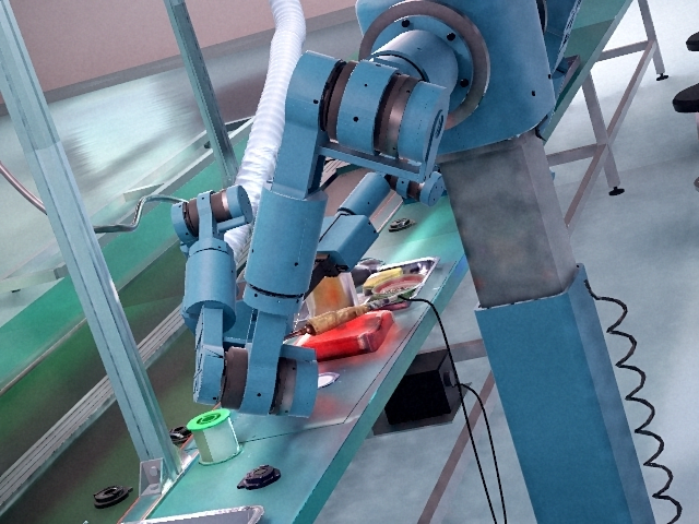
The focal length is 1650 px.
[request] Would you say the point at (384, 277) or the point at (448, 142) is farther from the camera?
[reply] the point at (384, 277)
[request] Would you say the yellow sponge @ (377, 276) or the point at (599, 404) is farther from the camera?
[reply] the yellow sponge @ (377, 276)
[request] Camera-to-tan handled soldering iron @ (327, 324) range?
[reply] 264 cm
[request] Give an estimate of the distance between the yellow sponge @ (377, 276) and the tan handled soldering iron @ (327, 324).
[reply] 32 cm
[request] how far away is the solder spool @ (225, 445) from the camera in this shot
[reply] 232 cm
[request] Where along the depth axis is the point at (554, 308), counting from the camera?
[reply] 231 cm
